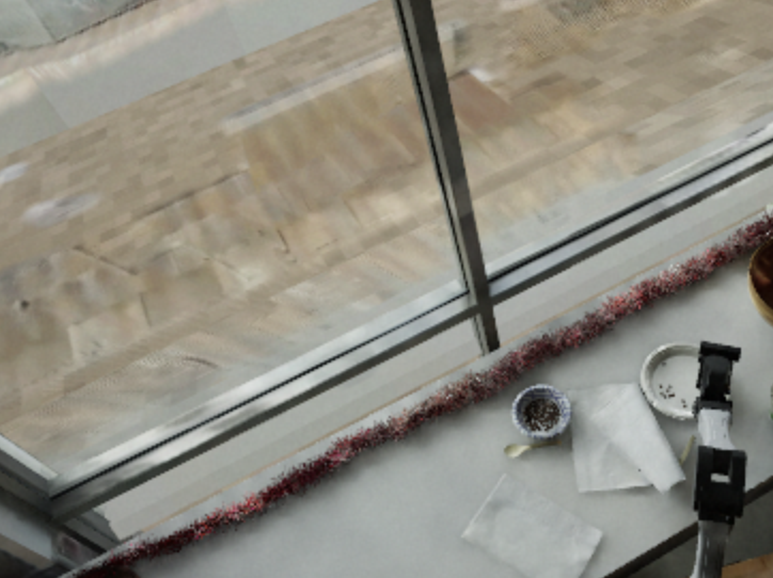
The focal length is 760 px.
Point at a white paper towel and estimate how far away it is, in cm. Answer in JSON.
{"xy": [519, 521], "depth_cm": 179.8}
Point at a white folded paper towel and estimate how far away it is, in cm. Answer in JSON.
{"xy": [605, 438], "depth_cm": 189.6}
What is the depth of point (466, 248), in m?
1.928
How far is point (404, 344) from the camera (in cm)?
209.6
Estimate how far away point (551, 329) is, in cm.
211.4
